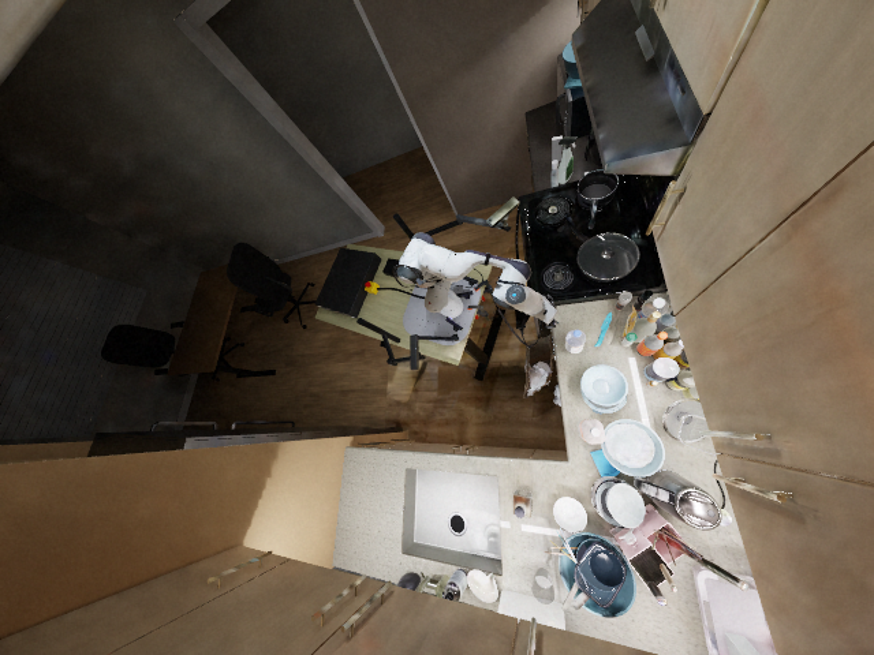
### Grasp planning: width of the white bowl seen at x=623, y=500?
13.6 cm

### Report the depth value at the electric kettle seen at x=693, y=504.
88.9 cm

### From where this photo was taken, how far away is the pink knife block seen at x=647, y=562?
90.0 cm

